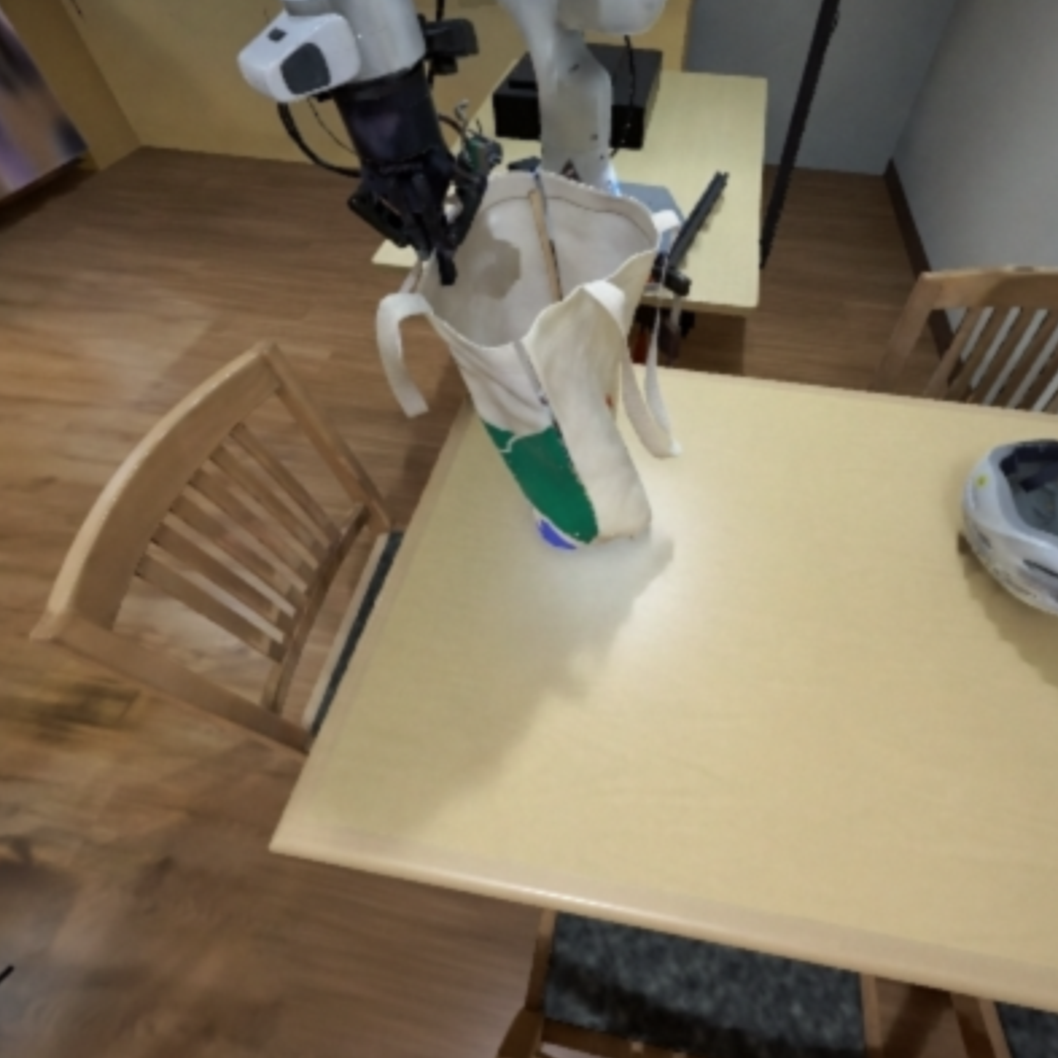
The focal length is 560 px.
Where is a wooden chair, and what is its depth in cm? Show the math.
Pixel: (184, 442)
Edge pixels: (167, 700), (306, 388)
Apparent size = sqrt((306 - 167)^2 + (700 - 388)^2) = 342 px
True size ≈ 46.3 cm
Distance = focal length * true size / apparent size = 560 * 46.3 / 342 = 75.8 cm
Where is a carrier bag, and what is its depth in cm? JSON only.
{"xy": [496, 305], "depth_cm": 71.0}
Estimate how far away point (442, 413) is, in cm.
195.4
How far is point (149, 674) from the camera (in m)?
0.62
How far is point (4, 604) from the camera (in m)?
1.49
